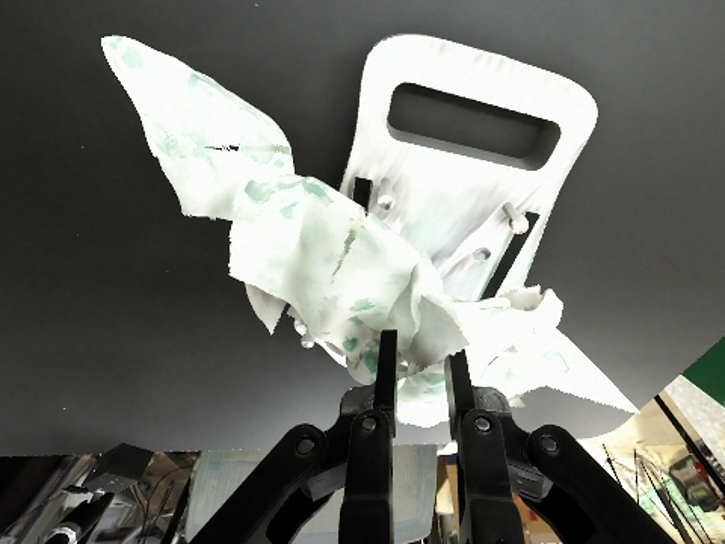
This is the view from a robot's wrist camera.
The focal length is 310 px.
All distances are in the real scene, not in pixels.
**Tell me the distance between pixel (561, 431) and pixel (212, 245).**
24.4 cm

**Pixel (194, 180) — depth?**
16.5 cm

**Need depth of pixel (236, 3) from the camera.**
15.6 cm

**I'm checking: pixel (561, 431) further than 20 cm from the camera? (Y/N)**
N

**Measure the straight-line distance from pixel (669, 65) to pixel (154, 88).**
25.9 cm

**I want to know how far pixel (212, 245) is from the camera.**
24.8 cm

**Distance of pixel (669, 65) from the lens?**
14.5 cm

